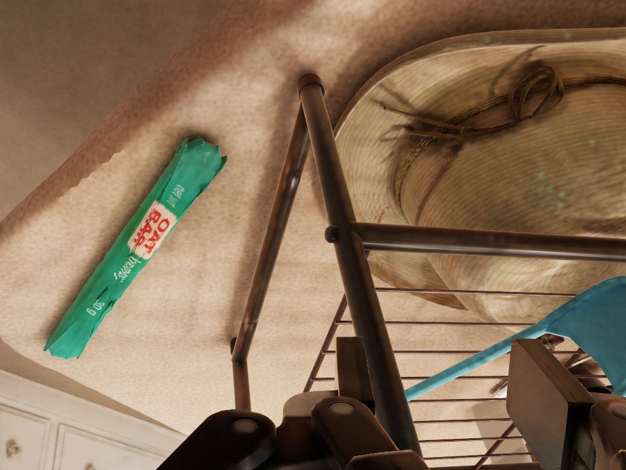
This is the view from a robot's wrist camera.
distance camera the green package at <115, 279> 49.2 cm
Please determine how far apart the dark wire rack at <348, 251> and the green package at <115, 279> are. 25.7 cm
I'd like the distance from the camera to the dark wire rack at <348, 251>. 30.1 cm
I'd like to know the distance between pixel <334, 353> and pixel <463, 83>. 19.9 cm
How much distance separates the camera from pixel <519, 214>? 38.5 cm
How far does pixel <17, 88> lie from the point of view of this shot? 123.4 cm
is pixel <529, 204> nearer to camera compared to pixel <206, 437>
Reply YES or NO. NO
